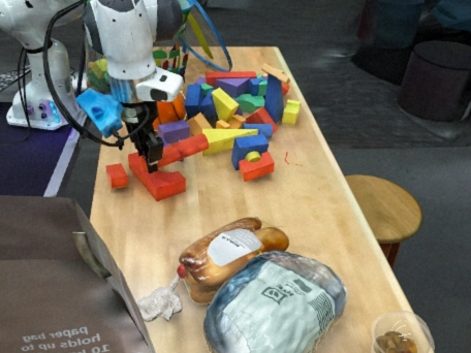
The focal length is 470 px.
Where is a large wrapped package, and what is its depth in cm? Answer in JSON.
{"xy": [250, 322], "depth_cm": 68.1}
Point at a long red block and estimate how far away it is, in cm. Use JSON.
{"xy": [185, 146], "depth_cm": 100.7}
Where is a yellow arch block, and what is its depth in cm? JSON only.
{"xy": [288, 115], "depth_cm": 131.1}
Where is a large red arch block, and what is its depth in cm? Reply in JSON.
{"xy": [164, 182], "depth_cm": 104.5}
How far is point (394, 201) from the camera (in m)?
1.594
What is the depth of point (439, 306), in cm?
211.6
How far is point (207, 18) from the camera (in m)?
1.340
